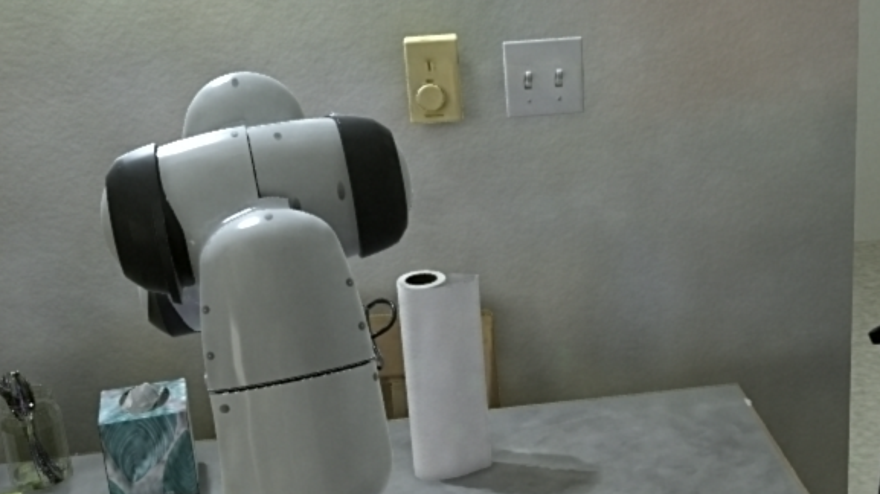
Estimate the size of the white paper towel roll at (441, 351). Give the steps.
True size ≈ 28.5 cm
Edge pixels: (436, 271), (451, 476)
Size in the image = √((451 − 436)² + (476 − 271)²) = 206 px
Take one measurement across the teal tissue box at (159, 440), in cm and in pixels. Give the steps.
True size ≈ 12.3 cm
Edge pixels: (102, 451), (193, 435)
Size in the image = √((193 − 102)² + (451 − 435)²) = 92 px
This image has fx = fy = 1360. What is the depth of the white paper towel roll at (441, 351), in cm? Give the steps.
Distance = focal length × true size / size in the image = 1360 × 28.5 / 206 = 188.2 cm
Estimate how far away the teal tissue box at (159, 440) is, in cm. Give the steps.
Distance = focal length × true size / size in the image = 1360 × 12.3 / 92 = 181.8 cm
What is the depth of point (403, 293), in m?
1.753
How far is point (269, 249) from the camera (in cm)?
85.2
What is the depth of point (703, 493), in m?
1.761
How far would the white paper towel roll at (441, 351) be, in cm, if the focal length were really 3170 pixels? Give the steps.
Distance = focal length × true size / size in the image = 3170 × 28.5 / 206 = 438.6 cm
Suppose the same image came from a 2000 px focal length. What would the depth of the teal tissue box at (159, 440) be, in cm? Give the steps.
Distance = focal length × true size / size in the image = 2000 × 12.3 / 92 = 267.4 cm
